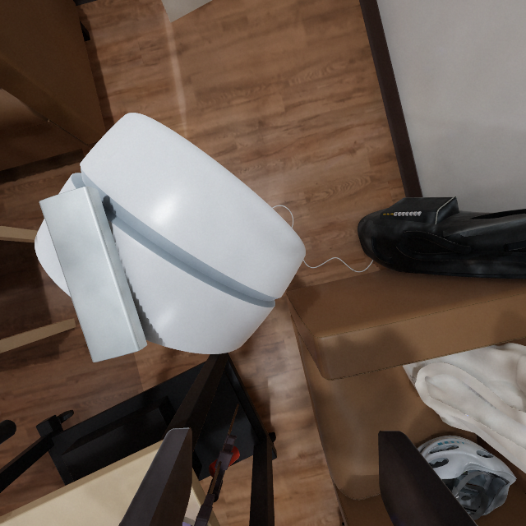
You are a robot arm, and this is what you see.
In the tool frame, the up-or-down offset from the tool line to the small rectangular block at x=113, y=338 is 15 millimeters up.
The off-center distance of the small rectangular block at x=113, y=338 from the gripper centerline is 86 millimeters to the left.
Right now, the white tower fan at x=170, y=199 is 121 millimeters from the gripper tips.
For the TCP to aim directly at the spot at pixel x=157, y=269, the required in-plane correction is 66 millimeters to the left and 51 millimeters up.
